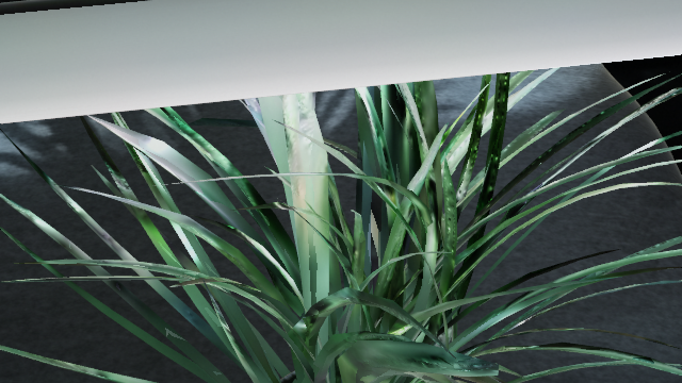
depth offset the point at <553, 243> relative to the point at <377, 380> - 0.4 m.
farther item, the point at <81, 205> vs the potted plant at pixel <400, 214> - The point at <81, 205>.
direct distance the point at <81, 205>–the potted plant at pixel <400, 214> - 0.5 m.
